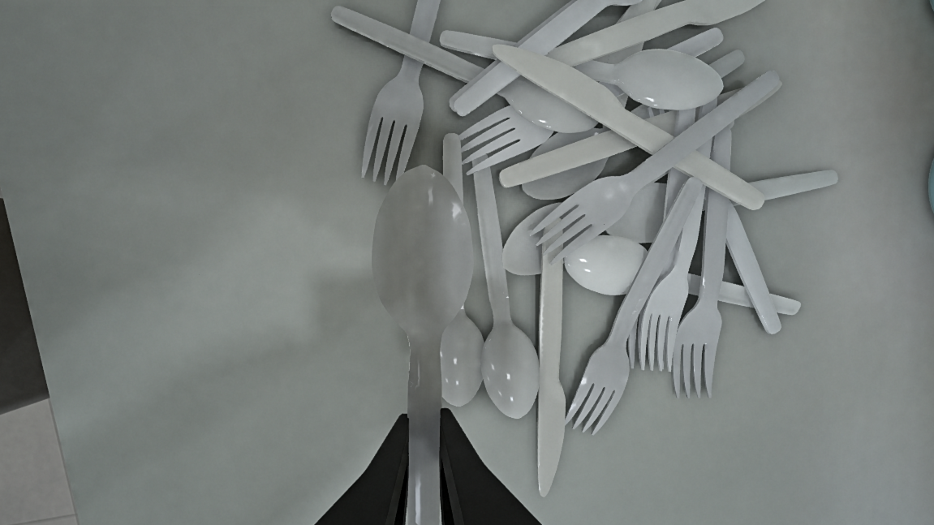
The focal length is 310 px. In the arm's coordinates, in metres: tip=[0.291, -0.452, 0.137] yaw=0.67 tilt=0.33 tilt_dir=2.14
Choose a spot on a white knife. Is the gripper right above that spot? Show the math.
White knife: at (547, 417)
Where the gripper would land: (421, 362)
Gap right in the picture ≈ 0.073 m
Gap up in the picture ≈ -0.031 m
Picture right, in the arm's axes = (cos(yaw), sin(yaw)) = (cos(0.67), sin(0.67)) = (0.784, 0.621)
Picture up, in the arm's axes = (-sin(yaw), cos(yaw)) = (-0.621, 0.784)
Move = gap right * picture right + gap up * picture up = 0.073 * (0.784, 0.621) + (-0.031) * (-0.621, 0.784) = (0.076, 0.021) m
New position = tip + move = (0.291, -0.452) + (0.076, 0.021) = (0.367, -0.431) m
Distance to move = sqrt(0.076^2 + 0.021^2) = 0.079 m
Lined up (within 0.02 m)? 0.079 >= 0.02, so no
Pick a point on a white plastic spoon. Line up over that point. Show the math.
White plastic spoon: at (658, 79)
Where the gripper would land: (421, 362)
Gap right in the picture ≈ 0.119 m
Gap up in the picture ≈ 0.152 m
Picture right, in the arm's axes = (cos(yaw), sin(yaw)) = (cos(0.67), sin(0.67)) = (0.784, 0.621)
Picture up, in the arm's axes = (-sin(yaw), cos(yaw)) = (-0.621, 0.784)
Move = gap right * picture right + gap up * picture up = 0.119 * (0.784, 0.621) + 0.152 * (-0.621, 0.784) = (-0.001, 0.193) m
New position = tip + move = (0.291, -0.452) + (-0.001, 0.193) = (0.290, -0.259) m
Distance to move = sqrt((-0.001)^2 + 0.193^2) = 0.193 m
Lined up before the move (within 0.02 m)? 0.193 >= 0.02, so no
